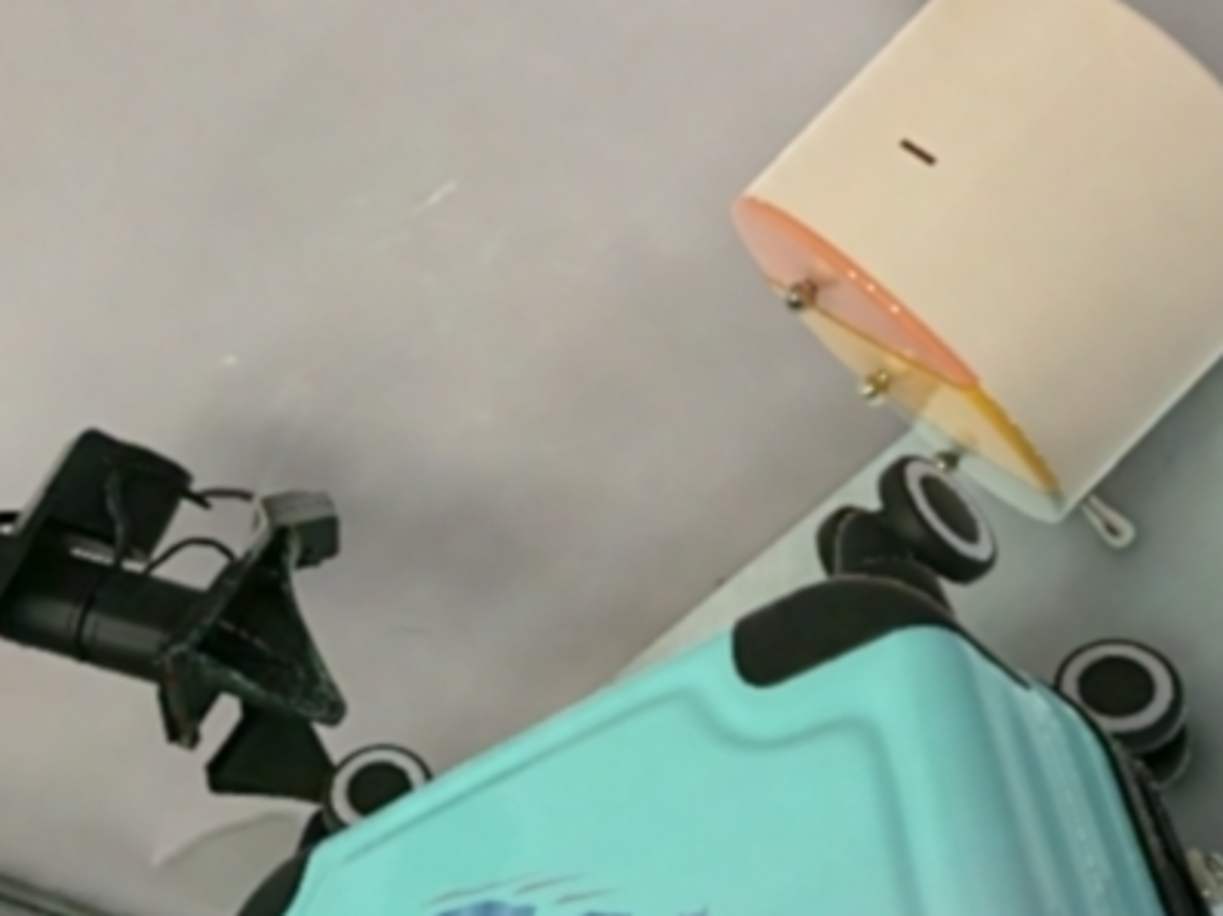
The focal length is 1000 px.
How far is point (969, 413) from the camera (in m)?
0.463
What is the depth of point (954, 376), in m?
0.439
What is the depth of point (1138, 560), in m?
0.542
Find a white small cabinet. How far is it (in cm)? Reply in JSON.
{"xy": [1021, 235], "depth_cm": 43.1}
